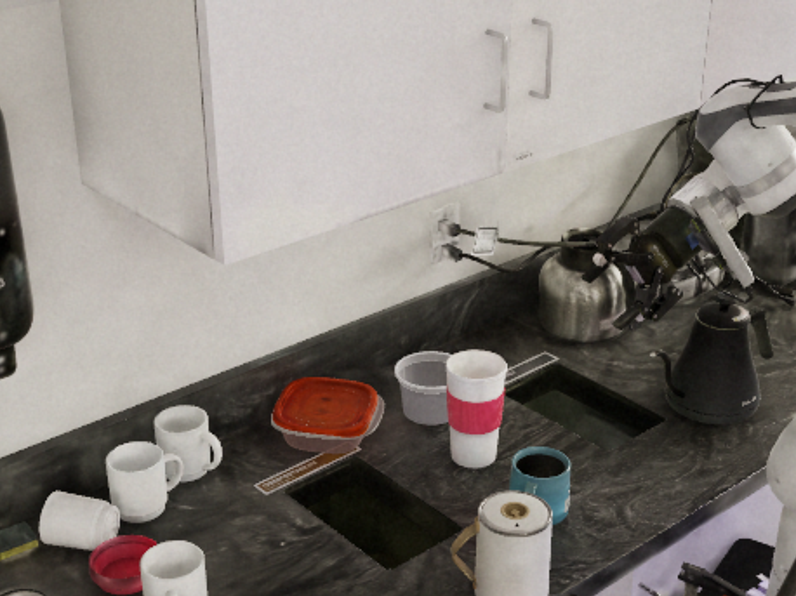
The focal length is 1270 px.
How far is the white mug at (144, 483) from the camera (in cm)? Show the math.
Actual span ≈ 11.2 cm
Edge pixels: (144, 441), (144, 520)
Apparent span = 520 - 441 = 79 px
Distance = focal length * actual span / apparent span = 1270 * 11.2 / 79 = 180.1 cm
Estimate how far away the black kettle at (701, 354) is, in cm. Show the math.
Actual span ≈ 17.1 cm
Edge pixels: (695, 316), (714, 423)
Apparent span = sqrt((714 - 695)^2 + (423 - 316)^2) = 109 px
Distance = focal length * actual span / apparent span = 1270 * 17.1 / 109 = 199.2 cm
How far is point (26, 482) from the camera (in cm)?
176.1
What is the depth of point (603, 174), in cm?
242.1
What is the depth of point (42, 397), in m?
1.76
